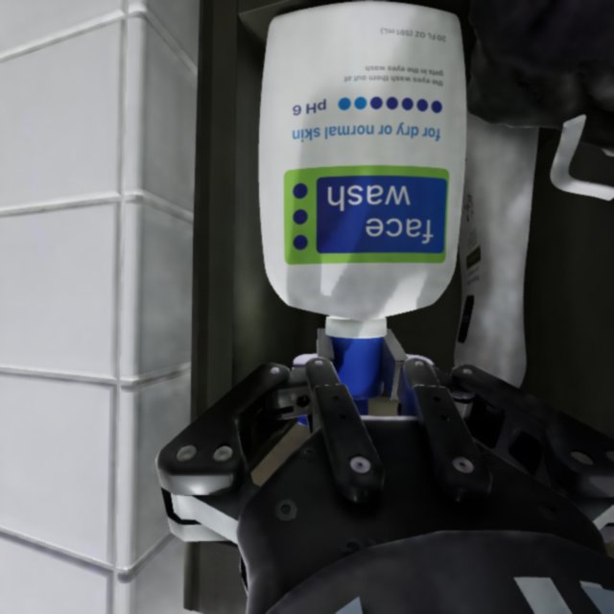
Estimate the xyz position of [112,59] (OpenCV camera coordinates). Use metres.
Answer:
(-0.079, -0.101, 0.125)

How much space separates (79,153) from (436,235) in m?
0.16

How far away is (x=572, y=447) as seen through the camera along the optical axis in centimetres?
8.7

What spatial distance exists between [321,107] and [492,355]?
6.62 inches

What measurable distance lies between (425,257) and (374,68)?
86mm

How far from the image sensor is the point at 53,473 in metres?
0.13

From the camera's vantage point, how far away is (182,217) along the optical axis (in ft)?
0.48

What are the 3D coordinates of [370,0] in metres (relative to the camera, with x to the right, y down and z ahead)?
(0.029, -0.139, 0.139)

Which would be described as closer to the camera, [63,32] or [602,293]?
[63,32]

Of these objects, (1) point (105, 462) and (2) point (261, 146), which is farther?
(2) point (261, 146)

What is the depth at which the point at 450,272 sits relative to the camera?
14.5 centimetres

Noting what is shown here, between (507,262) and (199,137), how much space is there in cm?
18.2

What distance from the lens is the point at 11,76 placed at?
0.14m

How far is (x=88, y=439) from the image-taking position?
0.12 m

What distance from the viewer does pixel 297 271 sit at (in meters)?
0.14

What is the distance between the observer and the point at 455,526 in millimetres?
68

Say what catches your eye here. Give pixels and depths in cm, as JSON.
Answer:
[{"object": "white pump bottle", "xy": [388, 143], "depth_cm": 13.5}]

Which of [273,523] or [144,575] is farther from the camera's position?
[144,575]
